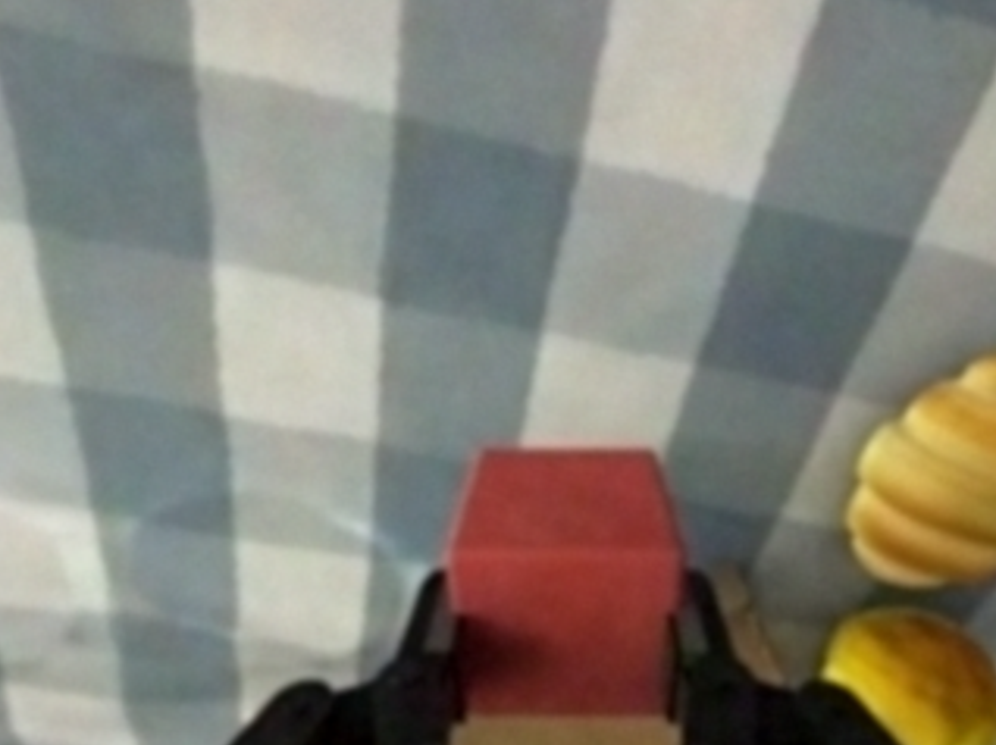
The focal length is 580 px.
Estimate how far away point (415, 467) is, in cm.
22.1
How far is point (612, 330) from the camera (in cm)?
19.6
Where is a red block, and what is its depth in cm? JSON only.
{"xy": [587, 536], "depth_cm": 12.3}
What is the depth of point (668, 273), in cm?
18.7
